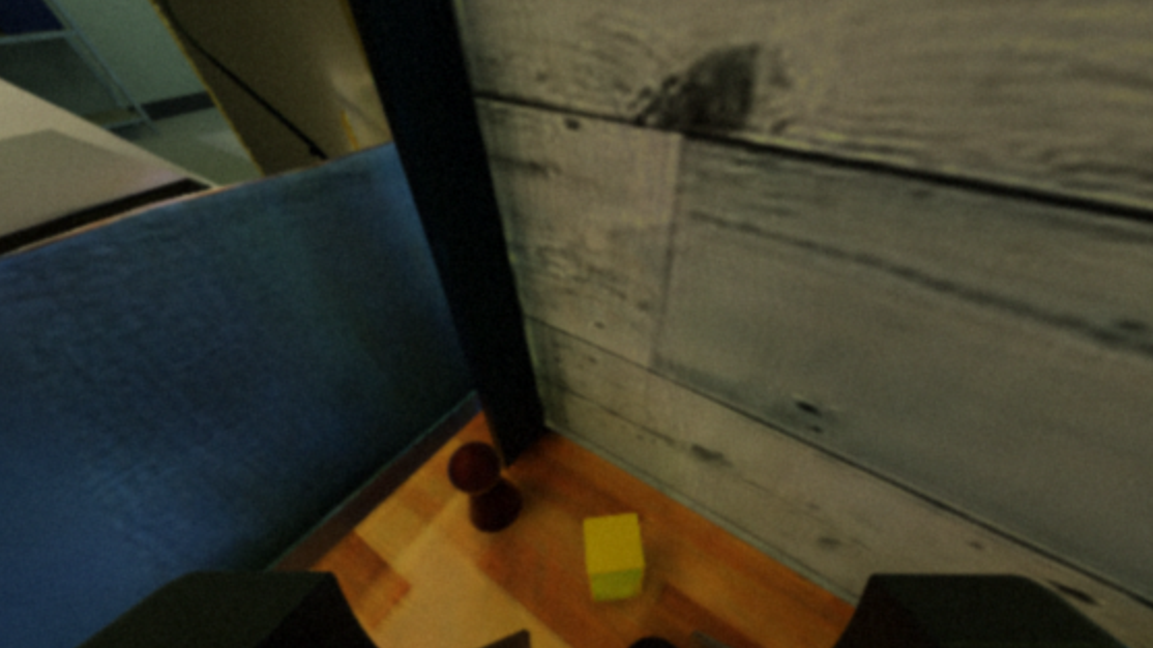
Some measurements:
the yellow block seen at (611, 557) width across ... 3 centimeters.
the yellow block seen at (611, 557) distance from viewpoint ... 20 centimeters.
